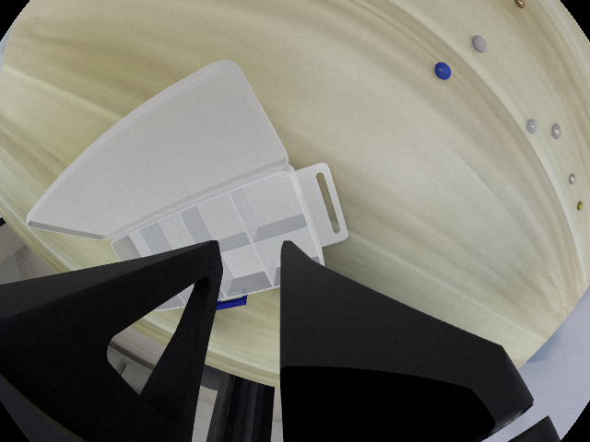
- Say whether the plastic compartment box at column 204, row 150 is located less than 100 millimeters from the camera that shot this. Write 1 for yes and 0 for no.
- 1
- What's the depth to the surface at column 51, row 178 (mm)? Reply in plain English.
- Estimated at 130 millimeters.
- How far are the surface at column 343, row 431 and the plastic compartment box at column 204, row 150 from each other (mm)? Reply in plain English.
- About 95 millimeters.
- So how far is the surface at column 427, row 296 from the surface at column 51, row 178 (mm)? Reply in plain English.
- It comes to 346 millimeters.
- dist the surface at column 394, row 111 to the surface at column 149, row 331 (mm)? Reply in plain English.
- 283 millimeters or so.
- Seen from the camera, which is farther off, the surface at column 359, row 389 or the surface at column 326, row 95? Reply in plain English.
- The surface at column 326, row 95 lies farther out.
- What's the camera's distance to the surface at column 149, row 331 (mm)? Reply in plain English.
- I'd estimate 196 millimeters.
